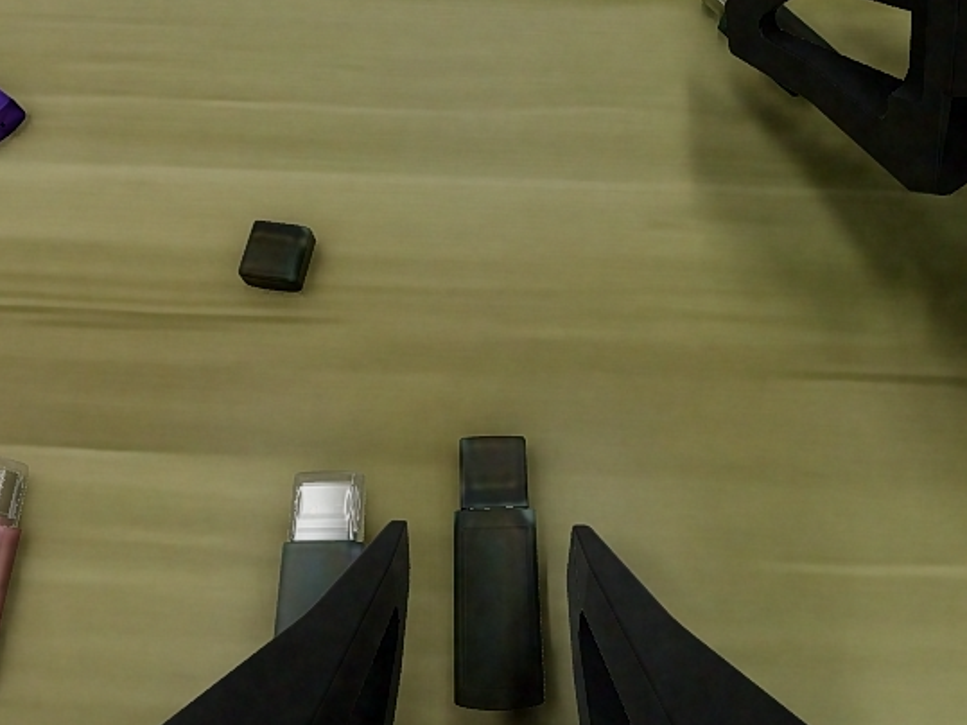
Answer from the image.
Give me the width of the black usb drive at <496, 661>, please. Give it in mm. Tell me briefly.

Close to 19mm.

